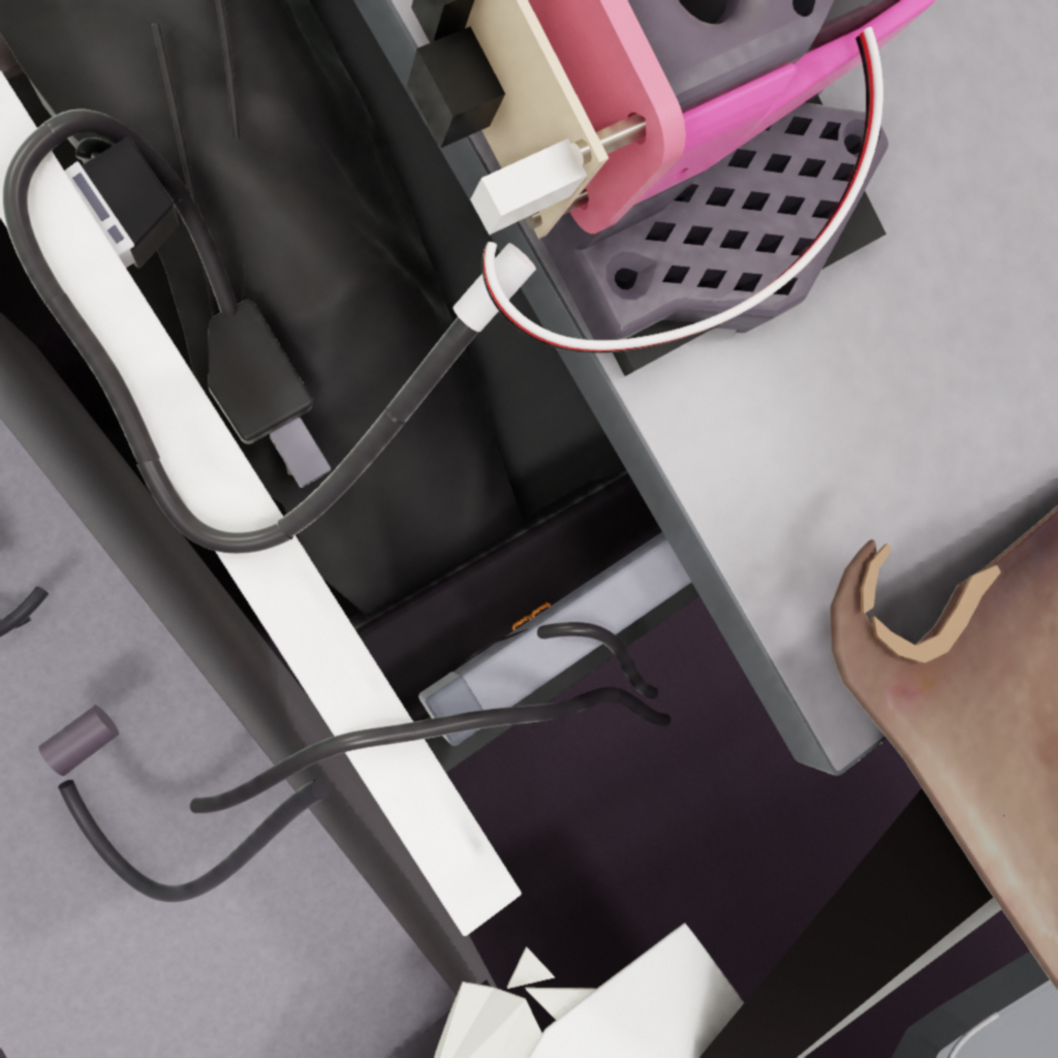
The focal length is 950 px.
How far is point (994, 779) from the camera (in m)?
0.208
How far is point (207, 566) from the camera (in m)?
0.902
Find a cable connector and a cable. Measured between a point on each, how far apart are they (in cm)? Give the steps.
Cable connector: at (262, 395), depth ≈ 24.0 cm
Cable: at (555, 711), depth ≈ 22.6 cm
Difference across the image ≈ 10.6 cm
Depth difference = 24.0 - 22.6 = 1.4 cm
Distance = √(difference across the image² + depth difference²) = √(10.6² + 1.4²) = 10.7 cm
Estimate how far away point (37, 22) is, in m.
0.248
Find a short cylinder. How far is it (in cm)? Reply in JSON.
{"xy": [79, 733], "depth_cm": 32.3}
